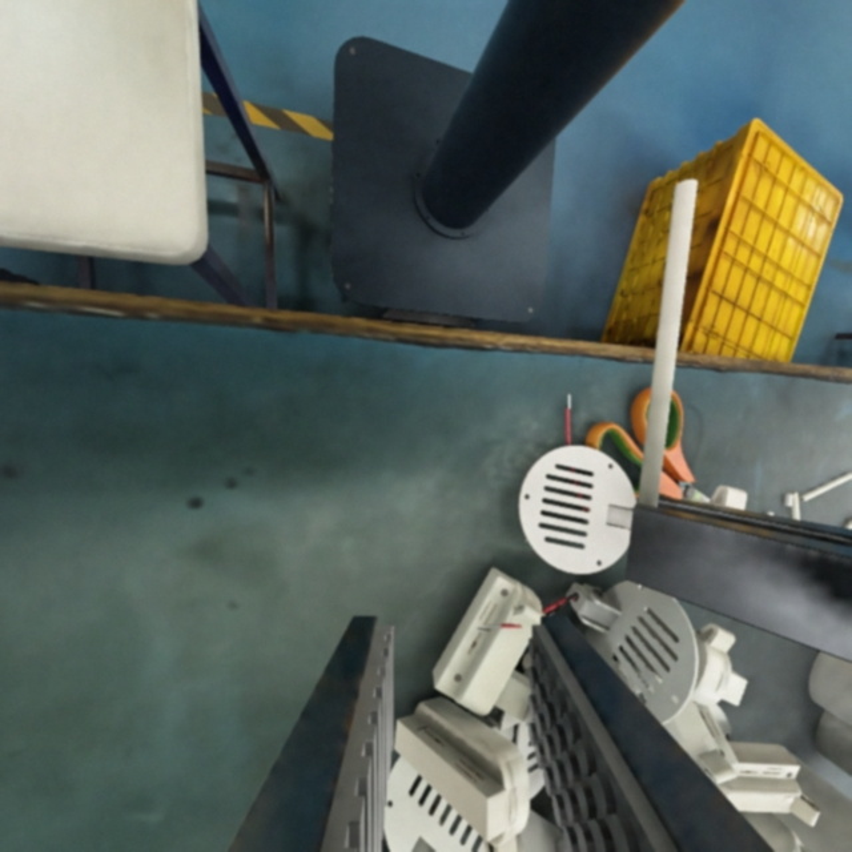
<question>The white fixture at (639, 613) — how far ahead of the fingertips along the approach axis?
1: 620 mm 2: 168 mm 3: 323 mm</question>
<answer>2</answer>
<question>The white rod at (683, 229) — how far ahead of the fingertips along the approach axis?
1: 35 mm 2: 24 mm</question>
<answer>1</answer>
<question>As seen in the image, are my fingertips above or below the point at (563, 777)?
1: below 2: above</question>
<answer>2</answer>
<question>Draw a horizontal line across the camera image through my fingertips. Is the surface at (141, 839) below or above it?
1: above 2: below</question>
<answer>2</answer>
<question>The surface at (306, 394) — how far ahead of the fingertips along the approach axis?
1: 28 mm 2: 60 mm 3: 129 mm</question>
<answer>3</answer>
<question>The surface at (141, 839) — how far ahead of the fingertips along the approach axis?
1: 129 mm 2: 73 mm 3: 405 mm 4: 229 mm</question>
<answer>1</answer>
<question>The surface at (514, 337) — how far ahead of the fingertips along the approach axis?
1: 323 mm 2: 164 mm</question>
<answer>2</answer>
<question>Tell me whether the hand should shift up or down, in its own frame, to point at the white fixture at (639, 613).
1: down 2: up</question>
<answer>1</answer>
